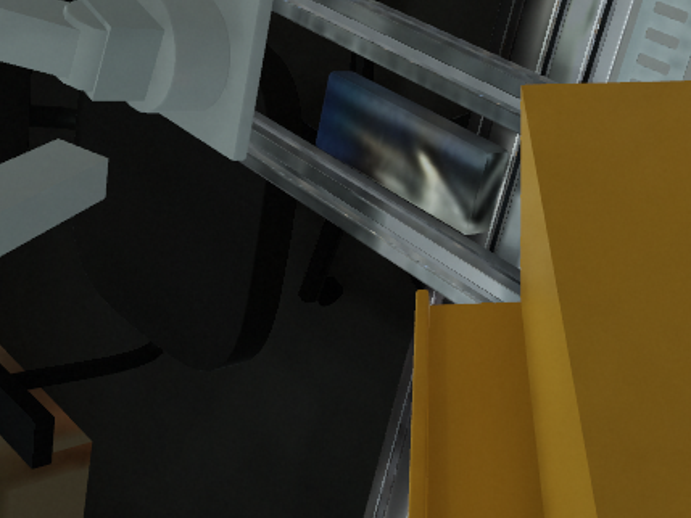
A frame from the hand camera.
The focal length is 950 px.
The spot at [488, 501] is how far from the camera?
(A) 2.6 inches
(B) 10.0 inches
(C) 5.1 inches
(A)
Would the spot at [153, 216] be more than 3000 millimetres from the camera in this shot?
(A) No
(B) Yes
(A)
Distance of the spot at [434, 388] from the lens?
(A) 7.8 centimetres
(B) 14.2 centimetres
(A)
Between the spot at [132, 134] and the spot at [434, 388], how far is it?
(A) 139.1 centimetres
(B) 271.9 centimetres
(A)
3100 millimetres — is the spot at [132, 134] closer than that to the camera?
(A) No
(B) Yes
(B)
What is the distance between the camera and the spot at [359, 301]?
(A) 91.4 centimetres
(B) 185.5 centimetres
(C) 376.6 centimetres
(B)
